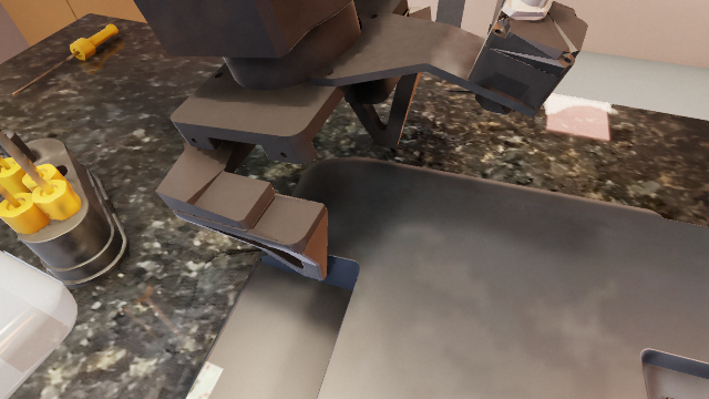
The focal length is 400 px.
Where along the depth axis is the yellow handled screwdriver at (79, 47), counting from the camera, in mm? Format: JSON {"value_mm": 404}
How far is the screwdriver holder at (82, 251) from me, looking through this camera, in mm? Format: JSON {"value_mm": 229}
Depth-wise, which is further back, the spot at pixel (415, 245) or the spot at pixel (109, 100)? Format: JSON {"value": "spot at pixel (109, 100)"}
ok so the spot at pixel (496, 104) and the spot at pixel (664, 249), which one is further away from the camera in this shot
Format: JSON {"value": "spot at pixel (664, 249)"}
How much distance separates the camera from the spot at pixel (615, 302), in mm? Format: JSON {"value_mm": 178}
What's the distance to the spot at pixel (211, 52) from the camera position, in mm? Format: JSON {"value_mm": 134}
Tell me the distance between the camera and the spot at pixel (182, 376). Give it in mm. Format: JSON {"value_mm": 206}
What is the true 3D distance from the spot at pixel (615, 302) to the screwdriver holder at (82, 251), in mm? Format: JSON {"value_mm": 279}
